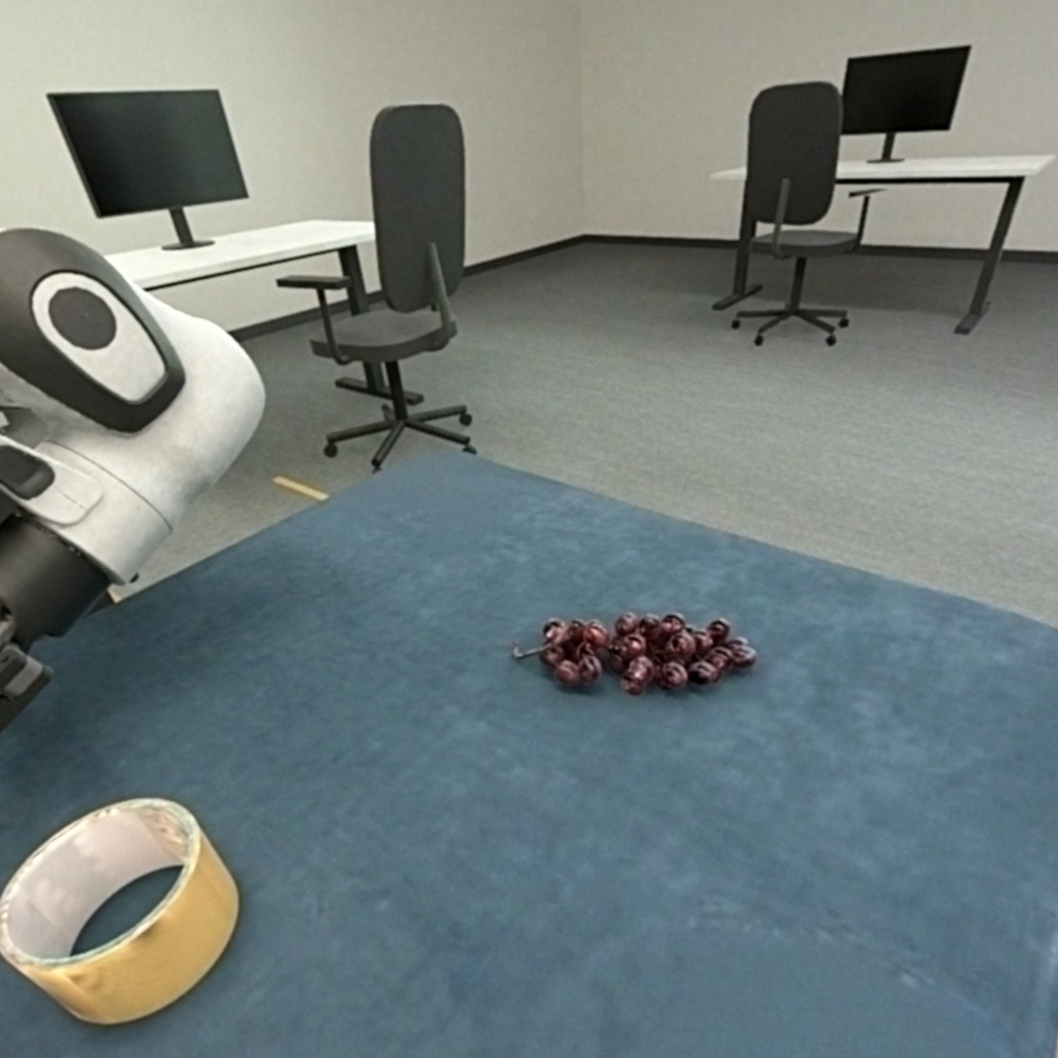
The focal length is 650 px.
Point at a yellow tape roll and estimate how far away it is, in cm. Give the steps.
Position in the image: (86, 856)
Edges: (59, 832), (177, 997)
Apparent span = sqrt((177 - 59)^2 + (997 - 832)^2) = 203 px
True span: about 10.2 cm
Depth = focal length * true span / apparent span = 650 * 10.2 / 203 = 32.7 cm
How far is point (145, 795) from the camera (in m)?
0.41
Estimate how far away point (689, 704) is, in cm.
44.7
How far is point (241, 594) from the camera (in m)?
0.59
